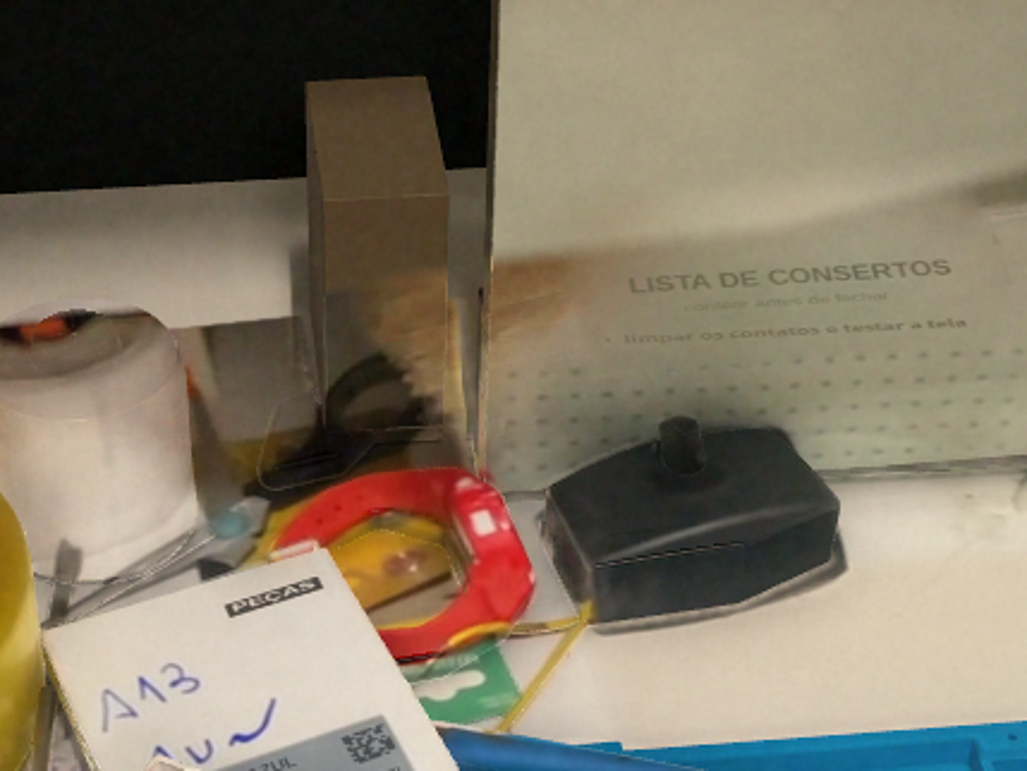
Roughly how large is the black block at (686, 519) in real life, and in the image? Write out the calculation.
True size ~ 7.5 cm
Edges: (562, 582), (804, 461)
Size in the image = sqrt((804 - 562)**2 + (582 - 461)**2) = 271 px
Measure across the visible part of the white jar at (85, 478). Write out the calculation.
True size ~ 7.7 cm
Edges: (69, 299), (95, 581)
Size in the image = sqrt((95 - 69)**2 + (581 - 299)**2) = 283 px
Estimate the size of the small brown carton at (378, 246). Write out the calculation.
True size ~ 9.8 cm
Edges: (378, 79), (378, 428)
Size in the image = 428 - 79 = 349 px
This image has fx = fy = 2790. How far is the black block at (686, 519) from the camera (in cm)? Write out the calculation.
Distance from the camera = focal length * true size / size in the image = 2790 * 7.5 / 271 = 77.2 cm
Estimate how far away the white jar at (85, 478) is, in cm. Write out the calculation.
Distance from the camera = focal length * true size / size in the image = 2790 * 7.7 / 283 = 75.9 cm
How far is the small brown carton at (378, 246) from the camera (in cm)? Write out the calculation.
Distance from the camera = focal length * true size / size in the image = 2790 * 9.8 / 349 = 78.3 cm
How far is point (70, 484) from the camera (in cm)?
73.4
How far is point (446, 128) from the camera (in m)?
0.894
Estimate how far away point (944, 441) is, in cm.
78.7
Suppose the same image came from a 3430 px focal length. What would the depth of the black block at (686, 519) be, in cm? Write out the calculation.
Distance from the camera = focal length * true size / size in the image = 3430 * 7.5 / 271 = 94.9 cm
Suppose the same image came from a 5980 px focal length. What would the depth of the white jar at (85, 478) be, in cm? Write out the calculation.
Distance from the camera = focal length * true size / size in the image = 5980 * 7.7 / 283 = 162.7 cm
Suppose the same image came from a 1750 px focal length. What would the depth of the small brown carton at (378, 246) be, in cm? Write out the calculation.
Distance from the camera = focal length * true size / size in the image = 1750 * 9.8 / 349 = 49.1 cm
